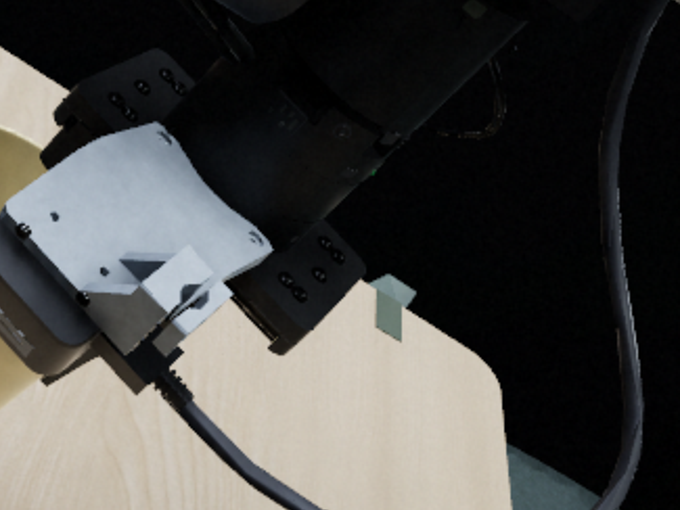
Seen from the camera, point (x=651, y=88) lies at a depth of 79.0 inches.
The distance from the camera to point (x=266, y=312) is 17.9 inches.
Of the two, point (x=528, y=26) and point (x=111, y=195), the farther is point (x=528, y=26).
